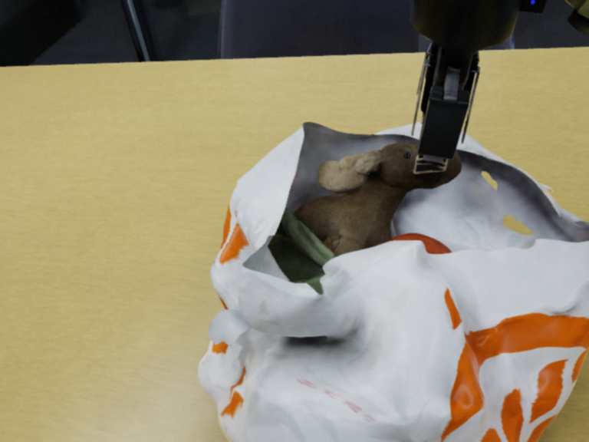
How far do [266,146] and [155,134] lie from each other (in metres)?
0.173

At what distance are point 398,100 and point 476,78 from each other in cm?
42.5

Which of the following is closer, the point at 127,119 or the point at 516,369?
the point at 516,369

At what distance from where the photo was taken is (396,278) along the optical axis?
0.414 meters

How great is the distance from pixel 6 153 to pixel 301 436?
26.99 inches

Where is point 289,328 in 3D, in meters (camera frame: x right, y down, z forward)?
(-0.003, 0.070, 0.386)

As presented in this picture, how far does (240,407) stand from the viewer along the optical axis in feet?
1.354

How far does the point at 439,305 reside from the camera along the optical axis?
40.0cm

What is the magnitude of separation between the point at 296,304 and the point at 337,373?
0.061 metres

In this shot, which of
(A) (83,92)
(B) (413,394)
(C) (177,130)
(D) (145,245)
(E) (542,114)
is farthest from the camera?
(A) (83,92)

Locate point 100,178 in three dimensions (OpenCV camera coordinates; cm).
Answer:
(-25.8, -5.7, 78.9)

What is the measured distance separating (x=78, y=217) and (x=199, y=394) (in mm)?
316

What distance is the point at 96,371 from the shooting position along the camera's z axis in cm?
55.6

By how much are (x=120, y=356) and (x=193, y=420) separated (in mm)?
107

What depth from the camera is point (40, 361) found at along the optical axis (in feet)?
1.873

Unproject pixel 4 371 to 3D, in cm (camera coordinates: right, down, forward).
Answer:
(-27.8, 14.3, 56.7)

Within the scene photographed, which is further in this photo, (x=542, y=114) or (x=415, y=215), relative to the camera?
(x=542, y=114)

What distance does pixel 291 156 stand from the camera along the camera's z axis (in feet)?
1.743

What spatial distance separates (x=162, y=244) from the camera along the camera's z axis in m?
0.680

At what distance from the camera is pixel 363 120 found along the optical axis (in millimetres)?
833

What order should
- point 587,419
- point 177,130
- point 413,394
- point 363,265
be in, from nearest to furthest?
point 413,394, point 363,265, point 587,419, point 177,130

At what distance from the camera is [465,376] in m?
0.382

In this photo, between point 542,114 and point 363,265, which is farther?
point 542,114
